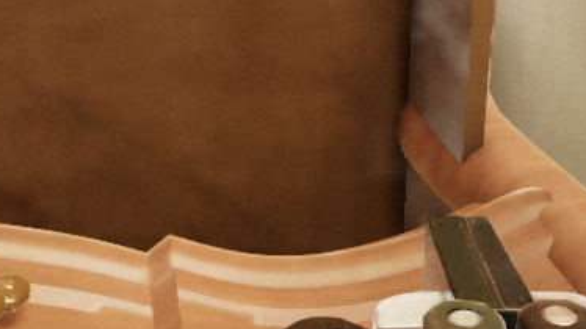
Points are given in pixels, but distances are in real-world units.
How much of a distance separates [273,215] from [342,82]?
7.0 cm

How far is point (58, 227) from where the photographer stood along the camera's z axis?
405 mm

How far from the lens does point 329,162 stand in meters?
0.416

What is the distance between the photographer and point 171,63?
15.23 inches

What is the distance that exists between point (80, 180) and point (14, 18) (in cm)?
7.5

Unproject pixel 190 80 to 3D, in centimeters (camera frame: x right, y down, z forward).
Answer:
(-4.4, -3.6, 39.1)

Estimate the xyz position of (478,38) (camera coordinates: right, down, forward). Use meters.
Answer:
(0.067, -0.046, 0.331)

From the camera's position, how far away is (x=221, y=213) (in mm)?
416

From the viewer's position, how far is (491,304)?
0.134m

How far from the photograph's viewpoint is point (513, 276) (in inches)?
5.64

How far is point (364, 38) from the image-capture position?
1.304 feet

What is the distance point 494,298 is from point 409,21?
276 mm

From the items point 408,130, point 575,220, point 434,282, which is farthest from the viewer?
point 408,130

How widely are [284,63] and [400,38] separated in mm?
52

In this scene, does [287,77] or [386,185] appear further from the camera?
[386,185]

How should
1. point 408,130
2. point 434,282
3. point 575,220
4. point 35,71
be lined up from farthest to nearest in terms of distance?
1. point 408,130
2. point 35,71
3. point 575,220
4. point 434,282

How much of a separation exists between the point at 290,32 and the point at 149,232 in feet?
0.364

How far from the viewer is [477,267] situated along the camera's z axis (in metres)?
0.146

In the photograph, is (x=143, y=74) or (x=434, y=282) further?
(x=143, y=74)

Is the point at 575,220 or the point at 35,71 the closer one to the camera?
the point at 575,220

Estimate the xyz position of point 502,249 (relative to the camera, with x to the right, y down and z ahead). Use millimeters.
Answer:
(35, 14, 153)

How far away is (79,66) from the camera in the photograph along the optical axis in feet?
1.249

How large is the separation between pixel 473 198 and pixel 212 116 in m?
0.125
